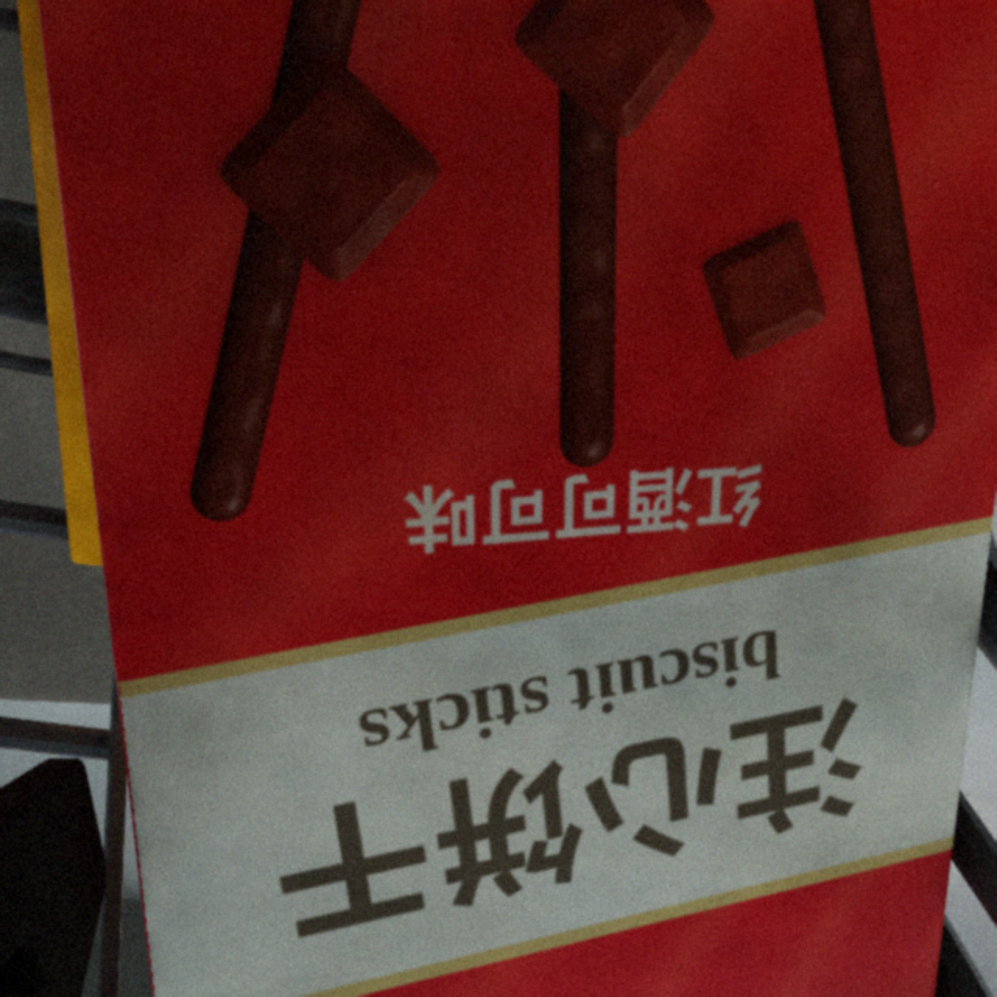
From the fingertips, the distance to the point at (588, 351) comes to 4.0 cm.
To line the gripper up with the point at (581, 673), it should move 0.2 cm to the left and 0.9 cm up.
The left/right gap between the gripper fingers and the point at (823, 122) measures 1.7 cm to the right.
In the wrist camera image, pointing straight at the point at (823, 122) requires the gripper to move up.
